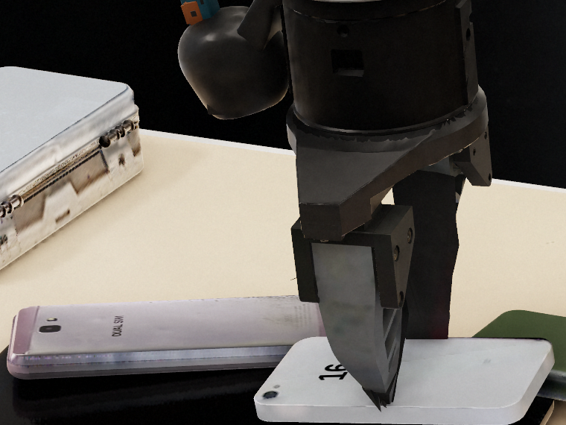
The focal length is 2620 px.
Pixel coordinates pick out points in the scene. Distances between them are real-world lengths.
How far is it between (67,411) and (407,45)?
23.3 cm

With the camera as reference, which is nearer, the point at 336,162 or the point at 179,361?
the point at 336,162

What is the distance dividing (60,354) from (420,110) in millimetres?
217

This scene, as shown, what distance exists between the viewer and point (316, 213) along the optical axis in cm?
93.4

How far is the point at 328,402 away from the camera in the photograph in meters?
1.028

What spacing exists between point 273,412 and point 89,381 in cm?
9.8

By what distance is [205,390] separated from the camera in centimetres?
108.0

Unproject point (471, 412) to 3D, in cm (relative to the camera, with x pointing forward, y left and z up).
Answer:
(100.2, -7.2, -7.7)

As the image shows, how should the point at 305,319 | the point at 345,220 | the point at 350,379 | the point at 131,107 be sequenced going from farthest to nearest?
the point at 131,107
the point at 305,319
the point at 350,379
the point at 345,220

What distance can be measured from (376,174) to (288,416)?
0.136 m

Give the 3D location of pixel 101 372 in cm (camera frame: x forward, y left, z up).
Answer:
(109.0, 7.5, -6.6)

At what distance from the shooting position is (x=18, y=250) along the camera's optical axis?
1.227 m

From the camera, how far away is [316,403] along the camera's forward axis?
3.375 ft

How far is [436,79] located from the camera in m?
0.957

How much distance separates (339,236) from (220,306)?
21.3 cm

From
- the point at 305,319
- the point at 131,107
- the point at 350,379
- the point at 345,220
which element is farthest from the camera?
the point at 131,107

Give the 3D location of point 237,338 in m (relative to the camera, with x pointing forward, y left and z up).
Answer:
(1.101, 0.019, -0.053)

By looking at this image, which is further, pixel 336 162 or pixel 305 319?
pixel 305 319

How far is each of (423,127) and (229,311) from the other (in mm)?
203

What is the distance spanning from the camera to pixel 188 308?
114.0 centimetres

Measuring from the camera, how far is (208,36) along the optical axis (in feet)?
3.249

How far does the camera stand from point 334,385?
1.041 metres

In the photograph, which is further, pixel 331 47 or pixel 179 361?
pixel 179 361
